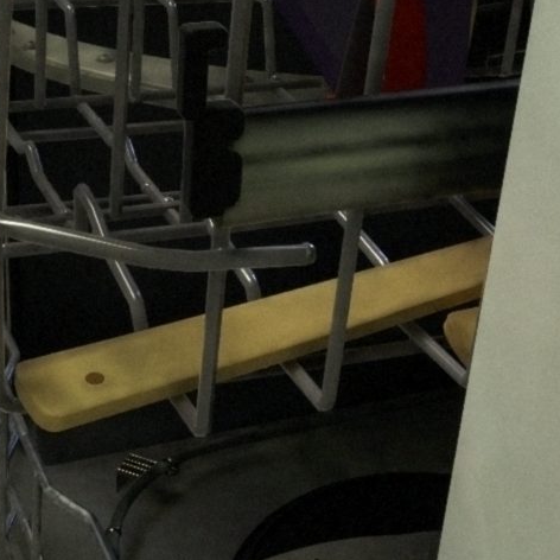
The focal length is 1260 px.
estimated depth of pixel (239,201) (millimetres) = 232
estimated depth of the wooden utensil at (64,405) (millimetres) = 289
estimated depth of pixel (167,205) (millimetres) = 392
